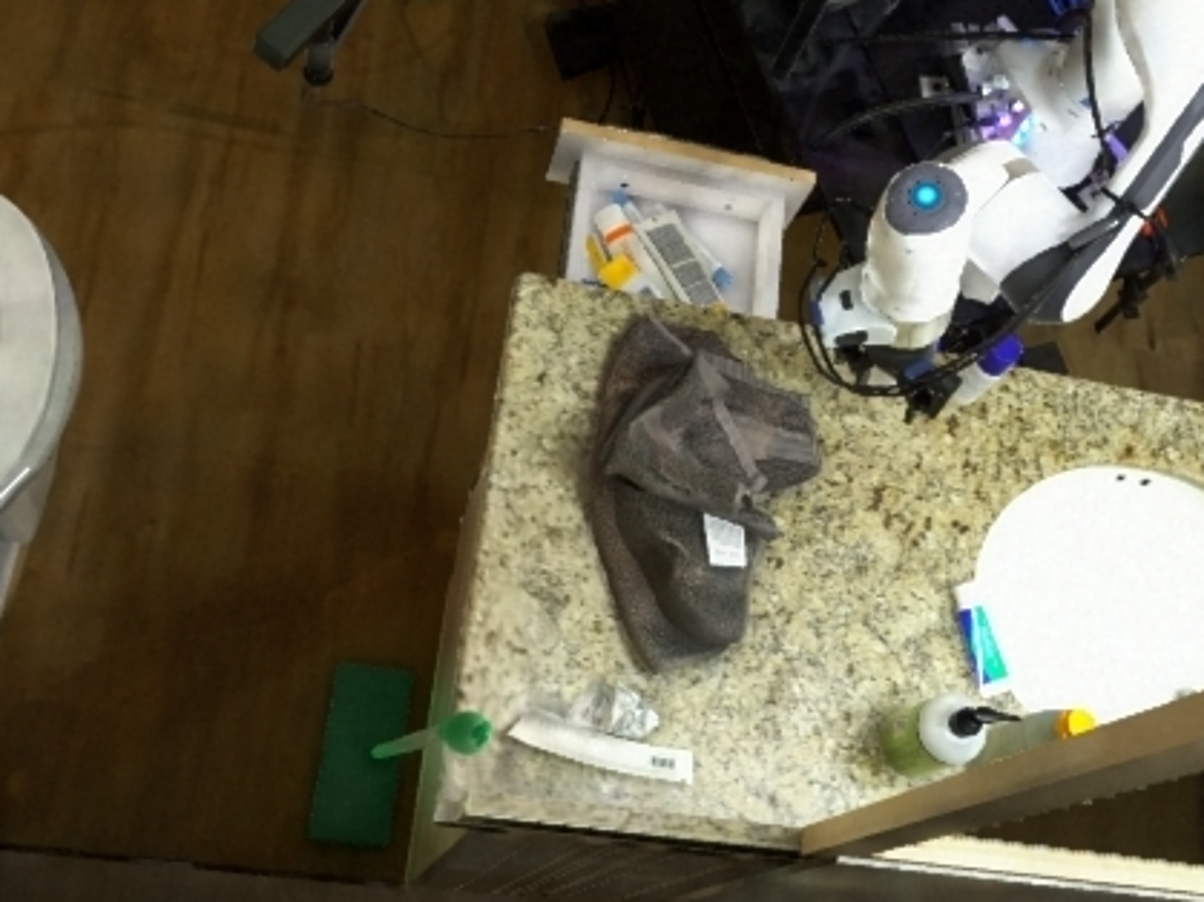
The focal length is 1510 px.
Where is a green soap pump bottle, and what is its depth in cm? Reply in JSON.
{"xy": [900, 739], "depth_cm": 145.8}
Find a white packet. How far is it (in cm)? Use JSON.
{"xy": [645, 759], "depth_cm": 143.6}
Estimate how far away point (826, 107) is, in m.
1.92
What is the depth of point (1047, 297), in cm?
126.1
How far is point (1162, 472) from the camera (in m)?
1.73
